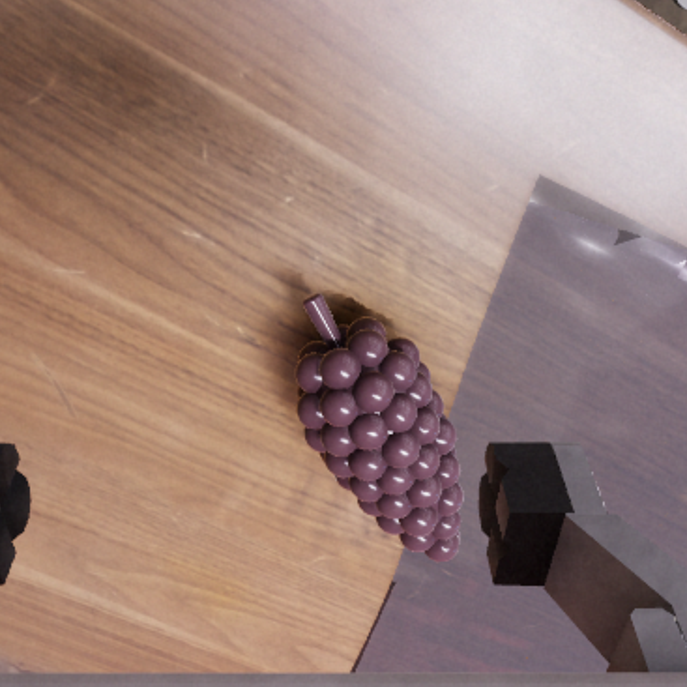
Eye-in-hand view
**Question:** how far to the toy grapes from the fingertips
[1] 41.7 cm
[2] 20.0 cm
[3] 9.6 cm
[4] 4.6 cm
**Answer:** [2]

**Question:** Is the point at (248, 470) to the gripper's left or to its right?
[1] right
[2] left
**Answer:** [2]

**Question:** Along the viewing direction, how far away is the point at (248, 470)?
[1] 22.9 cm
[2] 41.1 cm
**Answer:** [2]

